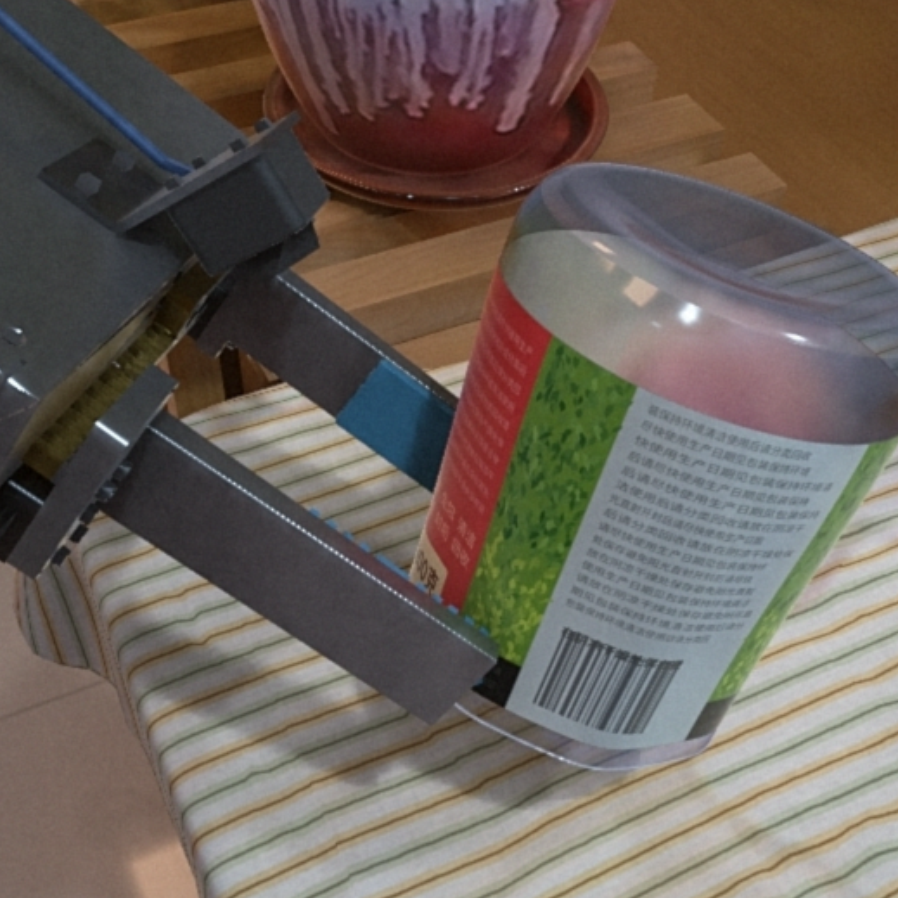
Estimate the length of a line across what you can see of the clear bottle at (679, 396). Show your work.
Actual span ≈ 12.5 cm
Opposite edges: (525, 743), (766, 202)
Apparent span = sqrt((766 - 525)^2 + (743 - 202)^2) = 592 px
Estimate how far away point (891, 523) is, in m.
0.385
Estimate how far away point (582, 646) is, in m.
0.238
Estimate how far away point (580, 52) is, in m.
0.487
